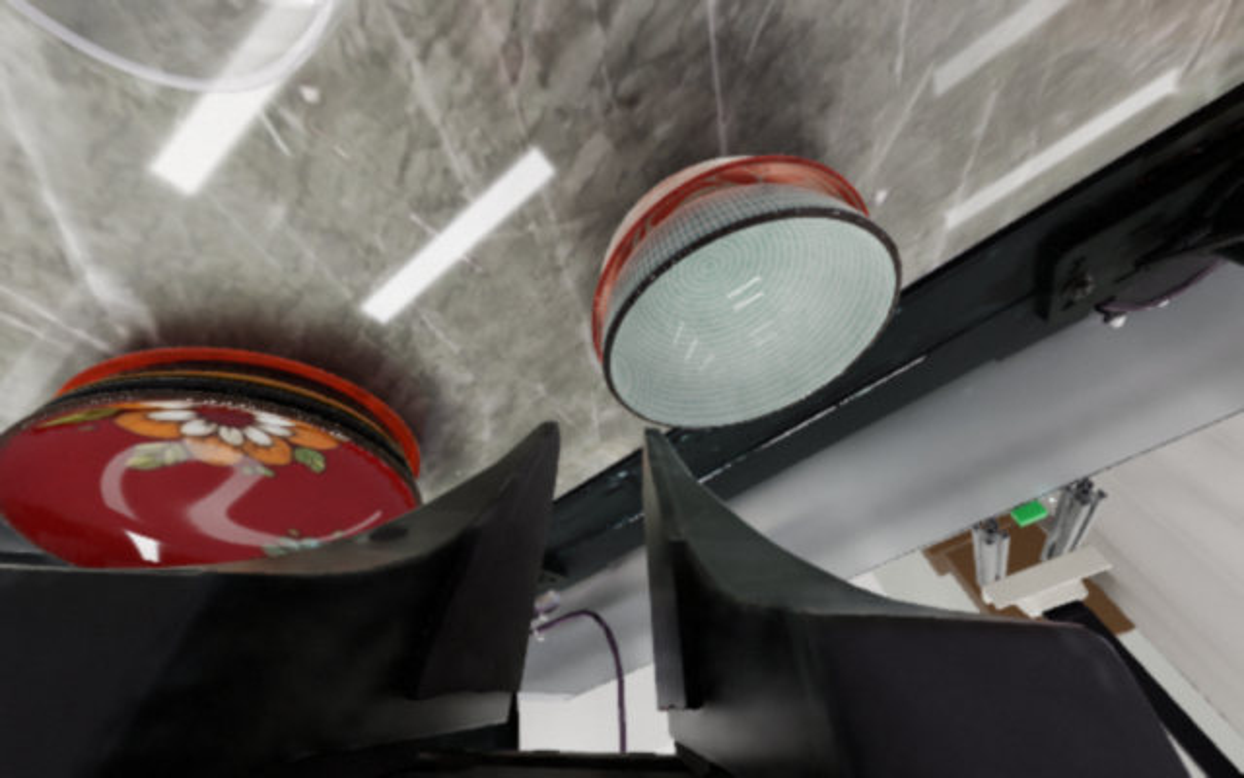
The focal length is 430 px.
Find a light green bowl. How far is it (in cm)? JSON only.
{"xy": [782, 273], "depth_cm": 19.2}
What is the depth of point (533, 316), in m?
0.224
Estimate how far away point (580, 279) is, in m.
0.215
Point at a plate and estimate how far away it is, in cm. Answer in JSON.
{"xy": [232, 376], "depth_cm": 17.3}
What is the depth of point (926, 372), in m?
0.324
